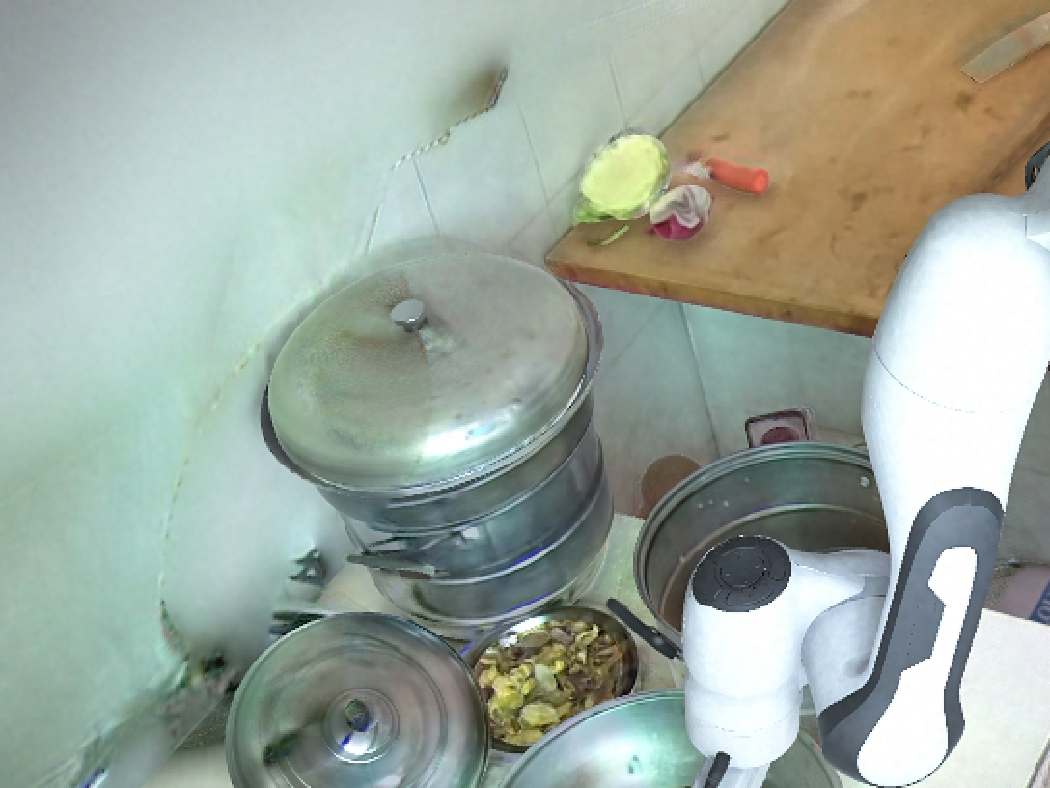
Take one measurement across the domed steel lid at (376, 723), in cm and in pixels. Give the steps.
True size ≈ 25.1 cm
Edges: (226, 723), (489, 723)
Size in pixels = 489 - 226 = 263 px
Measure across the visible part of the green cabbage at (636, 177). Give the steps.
True size ≈ 11.4 cm
Edges: (582, 177), (669, 177)
Size in pixels = 669 - 582 = 87 px
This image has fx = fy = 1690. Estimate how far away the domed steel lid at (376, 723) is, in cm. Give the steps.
Depth = focal length * true size / size in pixels = 1690 * 25.1 / 263 = 161.3 cm
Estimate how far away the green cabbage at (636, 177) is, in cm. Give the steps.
Depth = focal length * true size / size in pixels = 1690 * 11.4 / 87 = 221.4 cm
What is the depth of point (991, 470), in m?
1.060
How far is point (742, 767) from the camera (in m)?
1.267
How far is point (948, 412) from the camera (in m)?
1.036
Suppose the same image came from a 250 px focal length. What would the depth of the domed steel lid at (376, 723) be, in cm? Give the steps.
Depth = focal length * true size / size in pixels = 250 * 25.1 / 263 = 23.9 cm
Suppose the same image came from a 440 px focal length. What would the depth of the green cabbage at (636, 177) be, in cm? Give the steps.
Depth = focal length * true size / size in pixels = 440 * 11.4 / 87 = 57.7 cm
